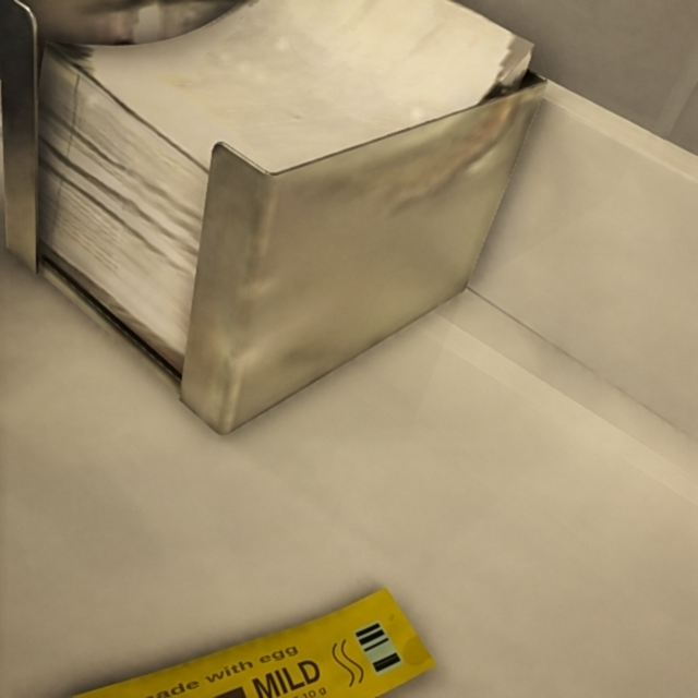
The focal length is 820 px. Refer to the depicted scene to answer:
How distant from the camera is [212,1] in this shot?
0.360m

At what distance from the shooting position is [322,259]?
0.911 feet

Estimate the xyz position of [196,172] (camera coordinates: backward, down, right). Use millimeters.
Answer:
(-272, -59, -51)

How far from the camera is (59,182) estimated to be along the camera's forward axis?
325 millimetres

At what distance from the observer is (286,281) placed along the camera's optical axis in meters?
0.268

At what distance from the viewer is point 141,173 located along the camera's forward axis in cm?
29.1

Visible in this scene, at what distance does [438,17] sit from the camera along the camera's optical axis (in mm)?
334

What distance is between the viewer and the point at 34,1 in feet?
0.973

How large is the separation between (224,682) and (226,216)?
0.439ft

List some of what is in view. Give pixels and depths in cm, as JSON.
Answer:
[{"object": "metal napkin holder", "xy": [348, 287], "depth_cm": 30.5}]

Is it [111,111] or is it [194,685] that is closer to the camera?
[194,685]

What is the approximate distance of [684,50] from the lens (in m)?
0.316

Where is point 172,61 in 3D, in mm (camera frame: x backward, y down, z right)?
(-335, -118, -72)

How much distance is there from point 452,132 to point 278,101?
0.073 m

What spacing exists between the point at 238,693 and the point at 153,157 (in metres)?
0.176

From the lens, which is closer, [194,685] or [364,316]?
[194,685]

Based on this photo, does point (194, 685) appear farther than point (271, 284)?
No

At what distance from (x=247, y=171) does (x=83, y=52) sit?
0.410 ft
